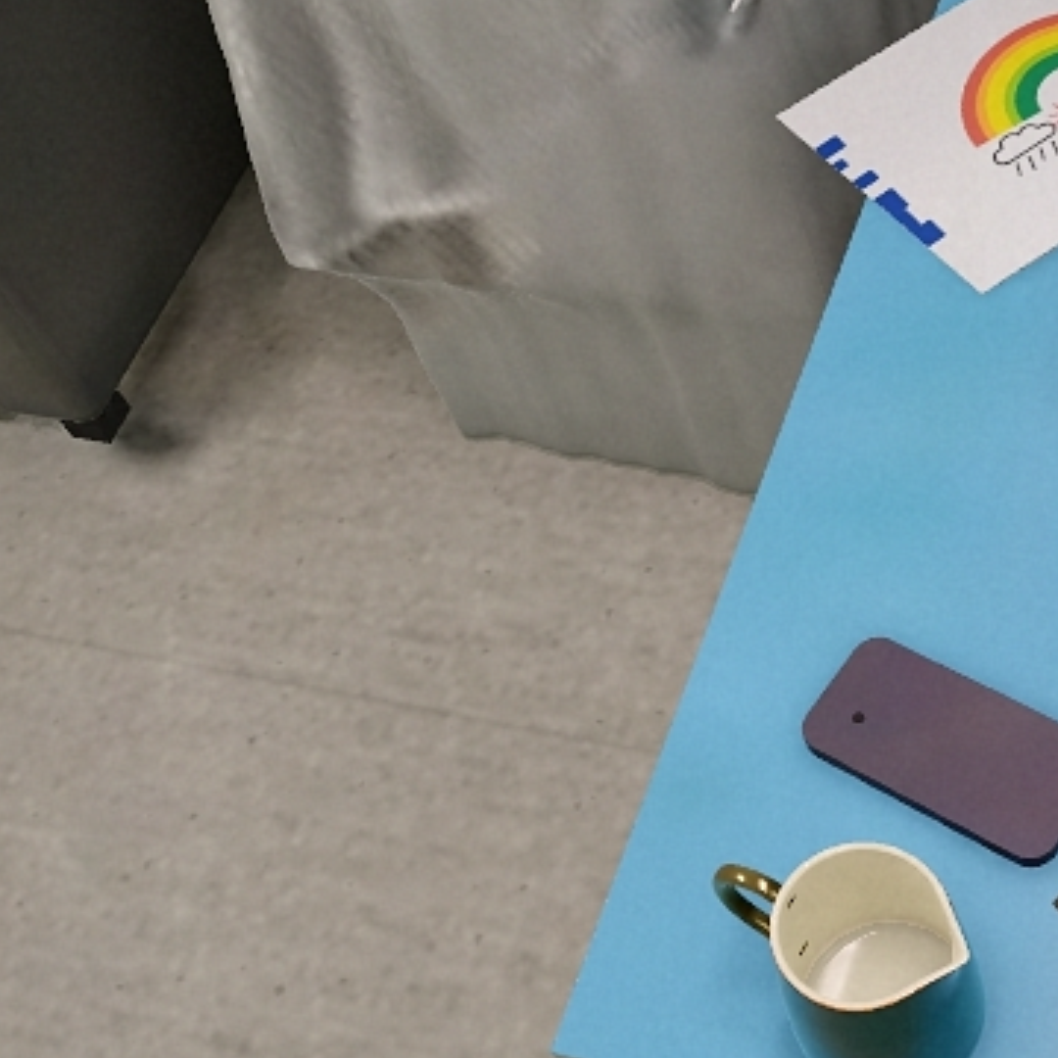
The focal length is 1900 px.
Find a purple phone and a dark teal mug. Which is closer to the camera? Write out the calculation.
Purple phone: pixel (906, 703), depth: about 108.4 cm
Dark teal mug: pixel (924, 991), depth: about 88.6 cm
Compare the depths: 88.6 < 108.4
Answer: dark teal mug
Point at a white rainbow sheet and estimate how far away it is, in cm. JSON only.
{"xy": [941, 119], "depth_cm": 134.5}
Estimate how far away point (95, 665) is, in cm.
230.5
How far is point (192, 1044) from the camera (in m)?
2.004
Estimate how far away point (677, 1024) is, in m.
1.014
